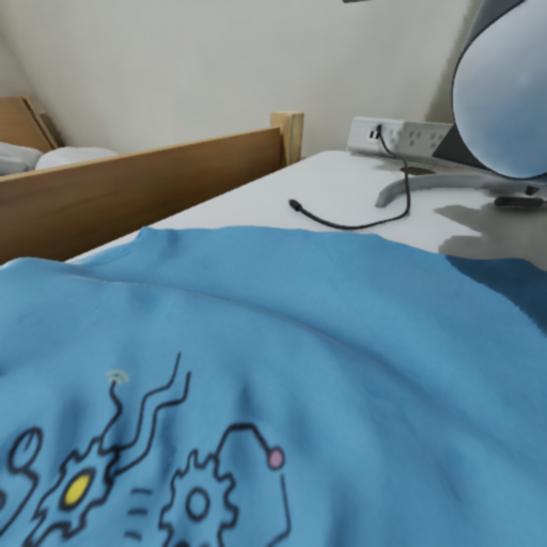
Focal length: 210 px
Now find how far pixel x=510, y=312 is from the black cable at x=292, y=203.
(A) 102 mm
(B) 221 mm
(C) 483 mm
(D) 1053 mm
(B)
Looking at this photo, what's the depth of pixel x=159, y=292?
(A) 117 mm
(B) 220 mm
(A)
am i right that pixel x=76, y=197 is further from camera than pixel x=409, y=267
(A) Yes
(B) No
(A)
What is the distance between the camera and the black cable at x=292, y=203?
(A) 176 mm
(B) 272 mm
(B)
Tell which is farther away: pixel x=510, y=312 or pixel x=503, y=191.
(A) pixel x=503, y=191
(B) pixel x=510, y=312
(A)
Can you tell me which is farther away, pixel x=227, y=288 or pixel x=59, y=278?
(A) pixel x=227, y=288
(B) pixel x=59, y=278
(A)
